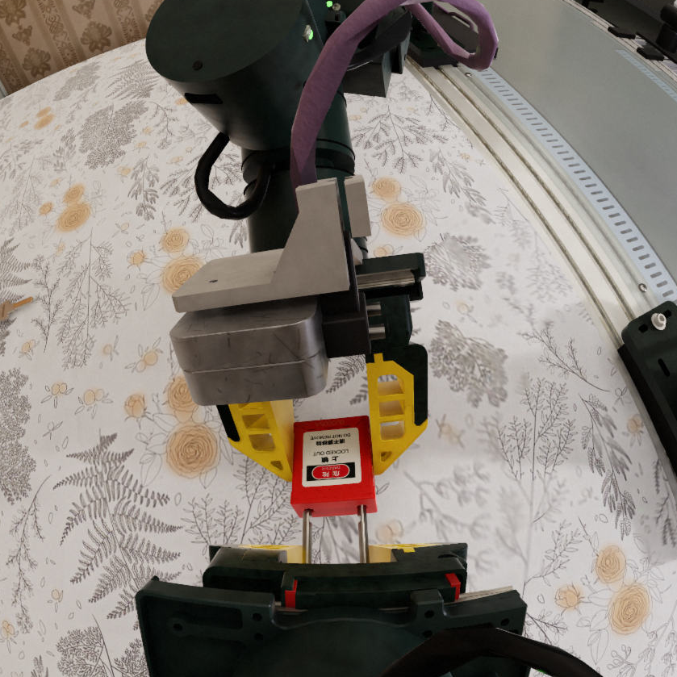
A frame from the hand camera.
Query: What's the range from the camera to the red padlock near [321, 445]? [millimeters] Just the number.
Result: 202
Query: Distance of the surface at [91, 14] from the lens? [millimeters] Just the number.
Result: 543
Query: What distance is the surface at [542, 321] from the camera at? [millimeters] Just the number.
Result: 310
